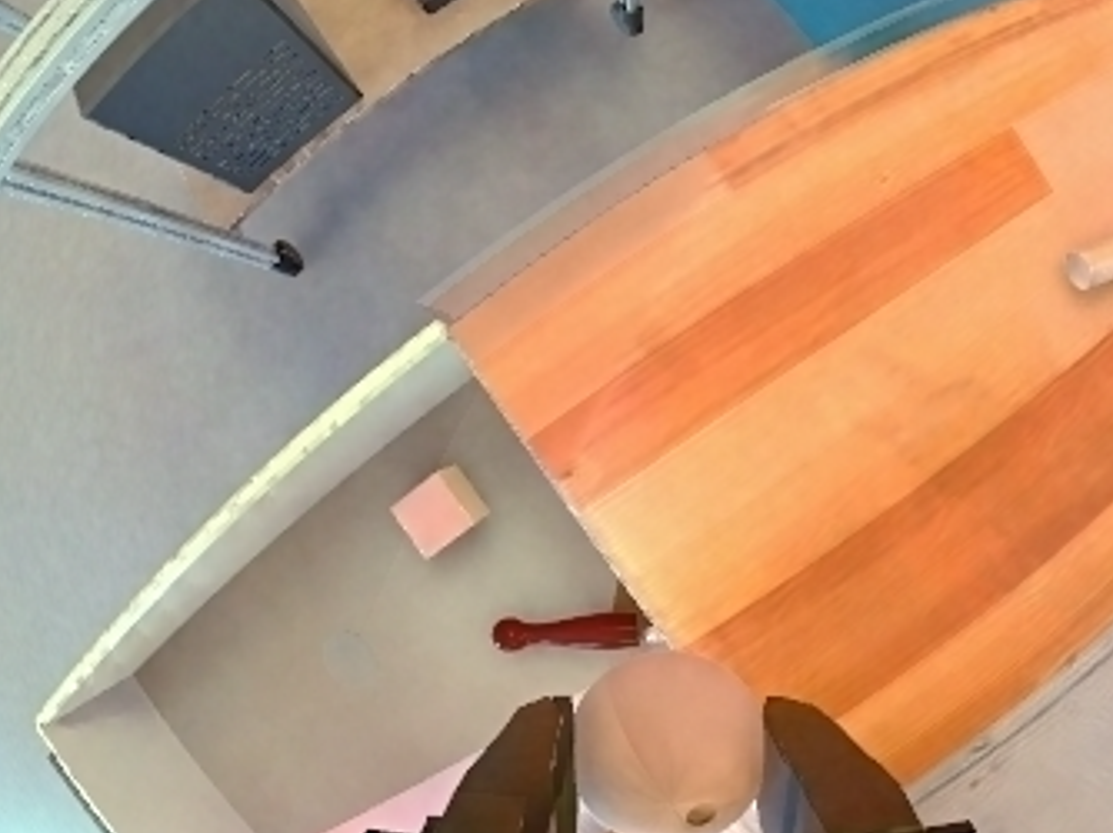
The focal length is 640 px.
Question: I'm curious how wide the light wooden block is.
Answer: 37 millimetres

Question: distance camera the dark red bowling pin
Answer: 299 millimetres

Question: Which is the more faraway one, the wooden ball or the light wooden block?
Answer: the light wooden block

